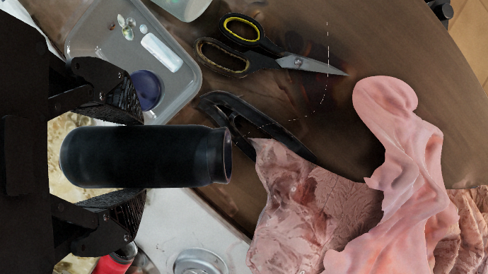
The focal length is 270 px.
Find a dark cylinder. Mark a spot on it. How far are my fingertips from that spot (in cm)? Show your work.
Where the fingertips would meet: at (140, 156), depth ≈ 19.7 cm
Dark cylinder: at (109, 168), depth ≈ 16.2 cm
Forward = object depth - fingertip depth = 16.2 - 19.7 = -3.5 cm
Right of the fingertips ≈ -0.9 cm
Down from the fingertips ≈ 0.6 cm
Total distance = √(forward² + right² + down²) = √((-3.5)² + (-0.9)² + 0.6²) = 3.7 cm
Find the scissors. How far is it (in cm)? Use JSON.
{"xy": [260, 63], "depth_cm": 31.1}
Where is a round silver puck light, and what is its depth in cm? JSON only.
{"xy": [199, 264], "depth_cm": 31.0}
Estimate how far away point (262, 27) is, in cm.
30.0
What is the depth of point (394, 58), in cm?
30.4
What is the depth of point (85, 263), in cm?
31.4
